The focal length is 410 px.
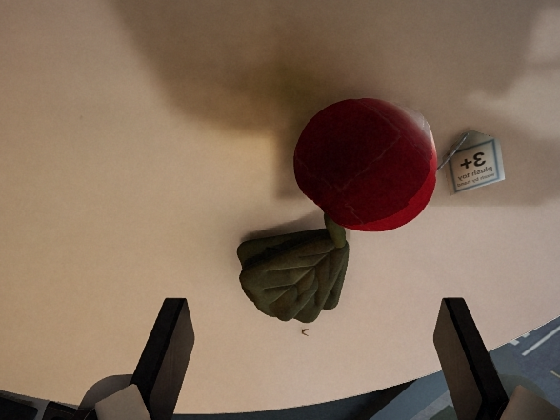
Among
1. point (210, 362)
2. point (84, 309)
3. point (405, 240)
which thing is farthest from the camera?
point (210, 362)

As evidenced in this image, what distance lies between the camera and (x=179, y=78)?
24.4cm

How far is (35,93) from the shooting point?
257mm

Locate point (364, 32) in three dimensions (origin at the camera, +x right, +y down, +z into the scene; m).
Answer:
(0.047, -0.098, 0.222)

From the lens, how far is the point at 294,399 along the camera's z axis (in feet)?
1.278

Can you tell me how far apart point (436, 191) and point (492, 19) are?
106mm

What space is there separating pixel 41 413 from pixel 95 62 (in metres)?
0.796

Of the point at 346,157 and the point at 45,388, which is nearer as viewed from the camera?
the point at 346,157

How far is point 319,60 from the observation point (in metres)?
0.232

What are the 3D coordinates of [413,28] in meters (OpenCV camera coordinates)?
(0.074, -0.100, 0.219)

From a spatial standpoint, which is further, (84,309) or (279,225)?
(84,309)

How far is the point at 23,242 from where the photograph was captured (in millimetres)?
316

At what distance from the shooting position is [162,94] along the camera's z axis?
0.250 metres

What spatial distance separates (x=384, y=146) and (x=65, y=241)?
0.248 metres

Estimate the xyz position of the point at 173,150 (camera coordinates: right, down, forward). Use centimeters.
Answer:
(-6.8, -3.9, 26.8)

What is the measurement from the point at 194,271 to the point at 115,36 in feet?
0.555

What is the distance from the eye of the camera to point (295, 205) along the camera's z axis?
0.281 m

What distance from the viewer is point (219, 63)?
0.780ft

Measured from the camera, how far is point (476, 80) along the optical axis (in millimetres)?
229

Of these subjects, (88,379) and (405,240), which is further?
(88,379)

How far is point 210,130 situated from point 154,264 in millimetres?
121

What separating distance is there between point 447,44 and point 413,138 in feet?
0.229

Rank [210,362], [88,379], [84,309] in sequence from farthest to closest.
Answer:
[88,379], [210,362], [84,309]
